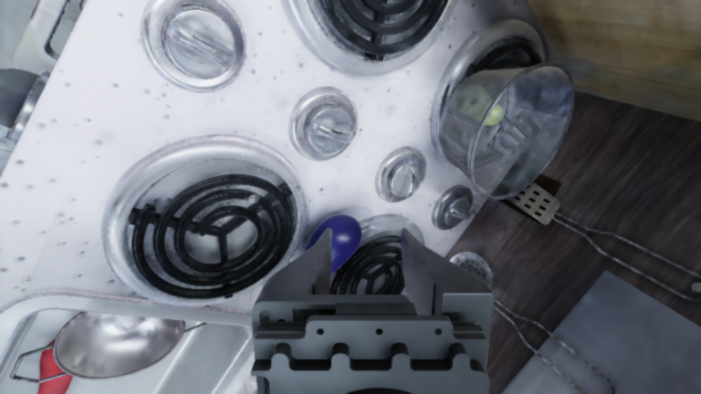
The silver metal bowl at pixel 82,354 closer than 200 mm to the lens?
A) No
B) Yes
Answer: A) No
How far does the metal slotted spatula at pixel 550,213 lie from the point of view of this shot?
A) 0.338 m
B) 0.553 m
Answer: A) 0.338 m
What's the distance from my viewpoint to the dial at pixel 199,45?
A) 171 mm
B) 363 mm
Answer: A) 171 mm
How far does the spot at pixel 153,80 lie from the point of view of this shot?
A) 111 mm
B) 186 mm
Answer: B) 186 mm
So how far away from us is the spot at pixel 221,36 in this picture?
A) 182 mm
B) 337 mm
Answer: A) 182 mm
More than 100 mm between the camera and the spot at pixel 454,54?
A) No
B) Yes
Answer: B) Yes
